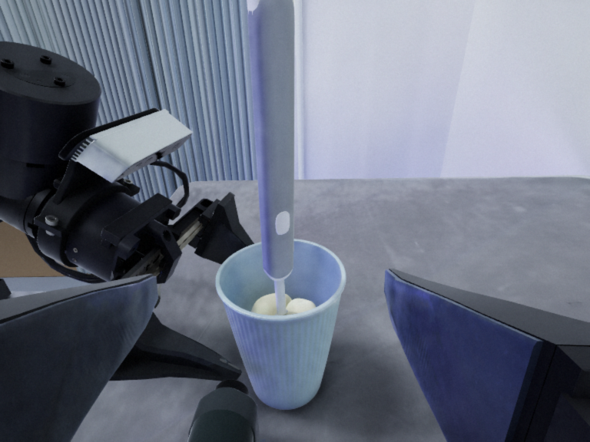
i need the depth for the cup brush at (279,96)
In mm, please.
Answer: 146 millimetres
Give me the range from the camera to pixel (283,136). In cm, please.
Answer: 15.6 centimetres
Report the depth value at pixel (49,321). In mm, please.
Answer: 78 millimetres
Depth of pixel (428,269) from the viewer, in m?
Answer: 0.389 metres
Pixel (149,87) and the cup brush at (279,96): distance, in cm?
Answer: 120.6 centimetres
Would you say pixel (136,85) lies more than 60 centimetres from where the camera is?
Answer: Yes
